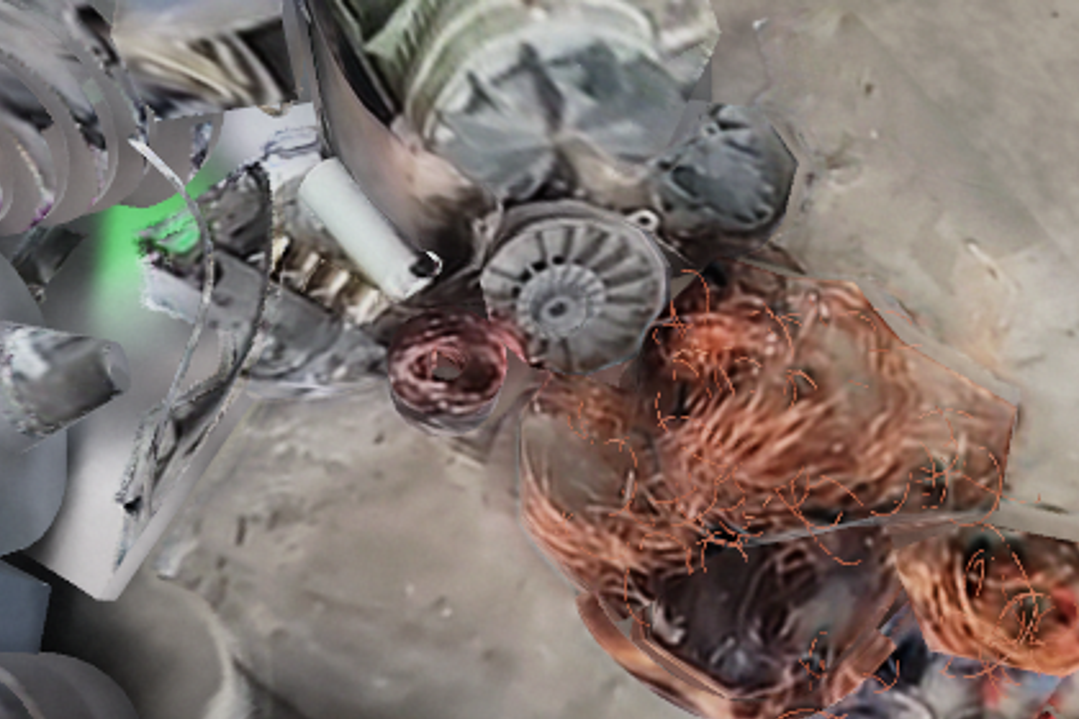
Q: I need the width of the small red coil near <440, 401>. In cm, please.
A: 5.2 centimetres
Q: Check whether the grey impeller near <538, 283> measures more than 12 centimetres from side to side.
A: No
Q: Judging from the image, how far is the small red coil near <440, 401> from the white capacitor near <389, 258> in cm?
A: 8.1 centimetres
